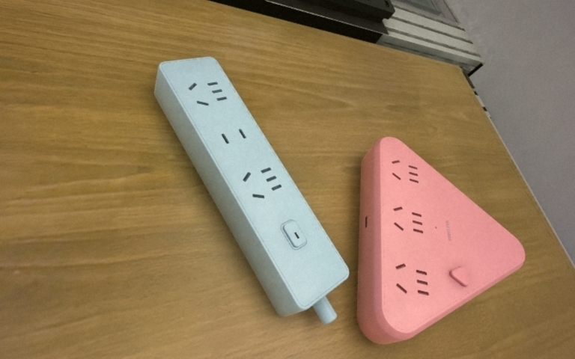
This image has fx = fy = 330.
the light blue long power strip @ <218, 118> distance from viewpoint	209 millimetres
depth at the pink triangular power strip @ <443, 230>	231 millimetres
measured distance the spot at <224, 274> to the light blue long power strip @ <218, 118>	95 millimetres
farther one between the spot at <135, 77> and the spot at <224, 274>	the spot at <135, 77>
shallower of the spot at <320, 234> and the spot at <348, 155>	the spot at <320, 234>
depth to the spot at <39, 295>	153 millimetres
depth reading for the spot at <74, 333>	152 millimetres
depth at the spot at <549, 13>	438 millimetres
